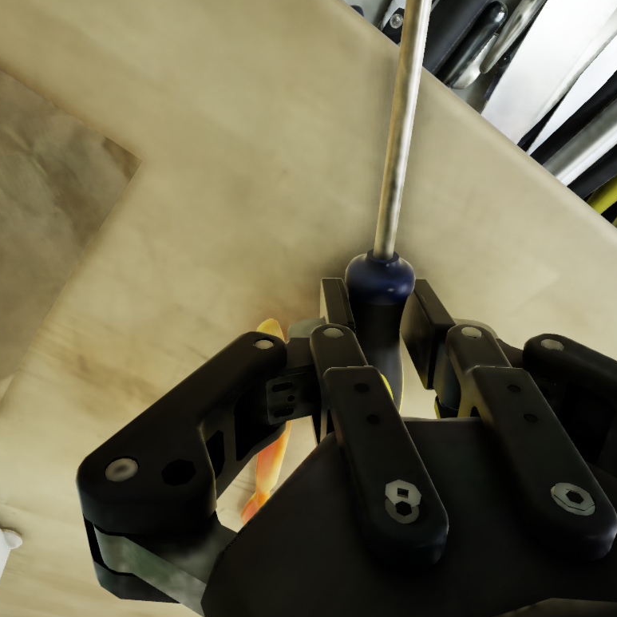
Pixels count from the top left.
What's the camera's distance to the knife located at (602, 67) (millimeters)? Just the number.
291
the depth at the spot at pixel (54, 610) (millimeters)? Just the number.
360
how far away is the screwdriver located at (369, 293) from the camera in this shot
(Unit: millimeters) Just the number.
146
Give me the depth of the silver utensil located at (579, 152). (Unit: millimeters) Just the number.
303
I'd like the distance from the camera to the spot at pixel (528, 550). (Unit: millimeters) Just the number.
73
I'd like to know which is nearer the camera: the spot at pixel (188, 168) or the spot at pixel (556, 478).
spot at pixel (556, 478)
Tell me the distance between the screwdriver located at (369, 293) and the silver utensil located at (579, 152). (Unit: millimeters) Just the number.
236
I'm wondering how far the spot at pixel (435, 124) is from the knife located at (602, 67). (Unit: millimeters) Just the number.
225
